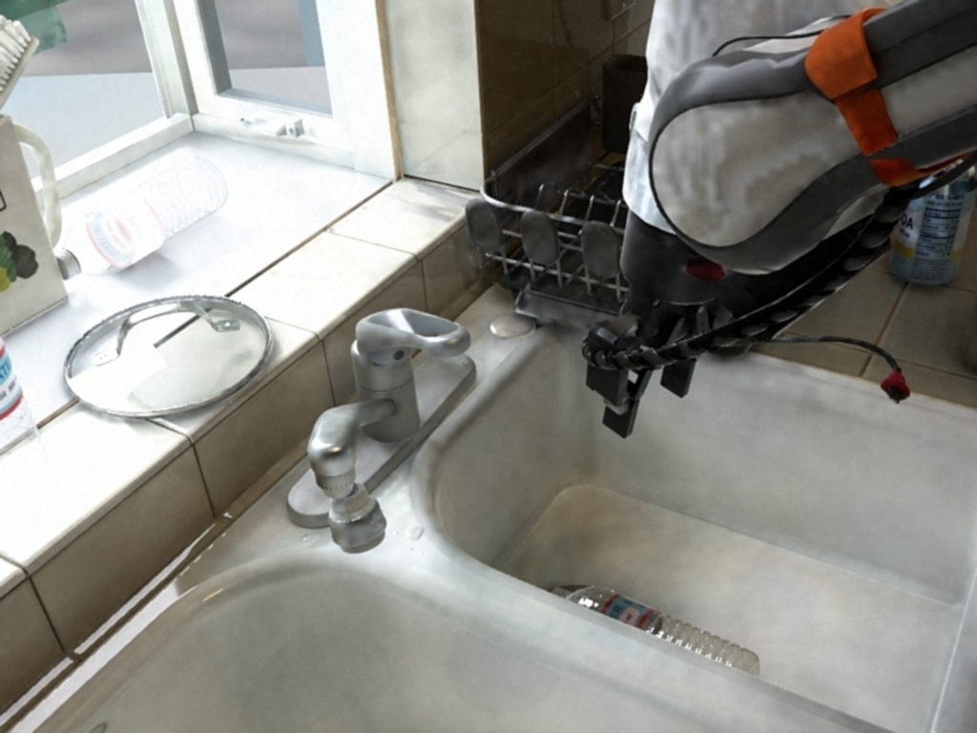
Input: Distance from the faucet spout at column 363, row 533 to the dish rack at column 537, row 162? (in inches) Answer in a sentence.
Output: They're about 24.1 inches apart.
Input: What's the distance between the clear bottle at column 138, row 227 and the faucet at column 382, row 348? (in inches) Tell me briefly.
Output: Just about 12.1 inches.
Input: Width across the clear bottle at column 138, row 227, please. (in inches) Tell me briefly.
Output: Just about 2.4 inches.
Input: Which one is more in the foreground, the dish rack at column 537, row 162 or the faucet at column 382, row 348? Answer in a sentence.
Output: The faucet is the nearer one.
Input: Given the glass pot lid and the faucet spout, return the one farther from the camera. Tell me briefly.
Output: Probably the glass pot lid.
